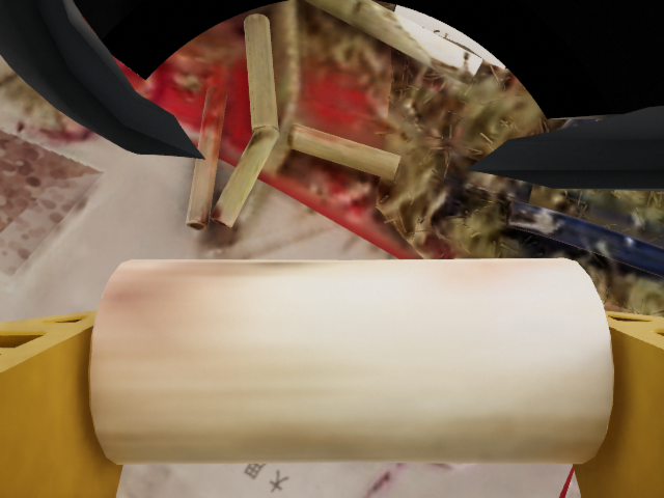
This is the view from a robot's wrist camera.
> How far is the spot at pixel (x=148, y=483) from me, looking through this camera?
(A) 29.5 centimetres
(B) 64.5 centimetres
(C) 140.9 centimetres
A
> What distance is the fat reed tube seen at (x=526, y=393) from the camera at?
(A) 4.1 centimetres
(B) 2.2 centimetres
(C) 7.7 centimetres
C
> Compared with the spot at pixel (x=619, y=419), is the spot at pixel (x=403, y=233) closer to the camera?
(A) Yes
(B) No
B
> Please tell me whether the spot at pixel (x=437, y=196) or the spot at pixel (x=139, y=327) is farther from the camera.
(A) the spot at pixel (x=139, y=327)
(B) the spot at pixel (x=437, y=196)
B
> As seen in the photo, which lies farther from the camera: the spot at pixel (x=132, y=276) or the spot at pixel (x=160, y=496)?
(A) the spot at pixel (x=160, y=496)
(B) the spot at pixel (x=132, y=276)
A
